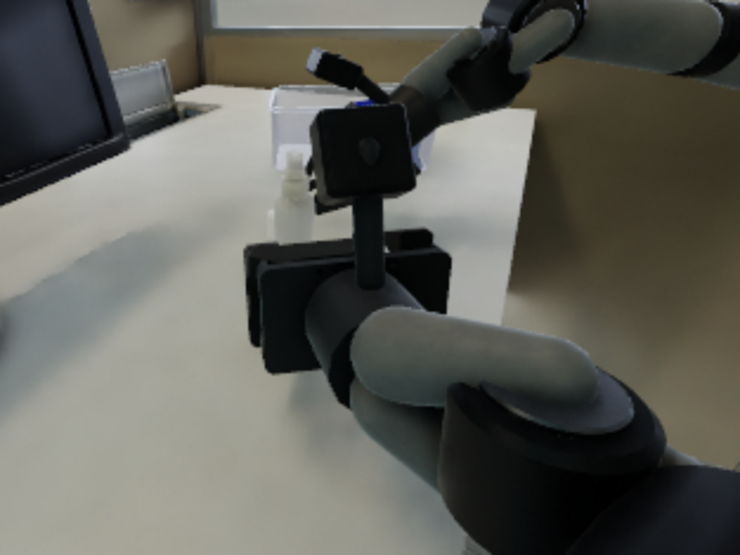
| the white spray bottle seen at column 294, row 220 vs pixel column 407, row 386 nearer camera | Pixel column 407, row 386 |
| depth to the cable hatch tray seen at column 187, row 107 | 36.9 inches |
| est. distance pixel column 263, row 520 to the white spray bottle seen at column 294, row 220 | 8.7 inches |
| pixel column 537, row 194 distance from lens | 43.7 inches |
| pixel column 533, row 447 camera depth | 6.1 inches |
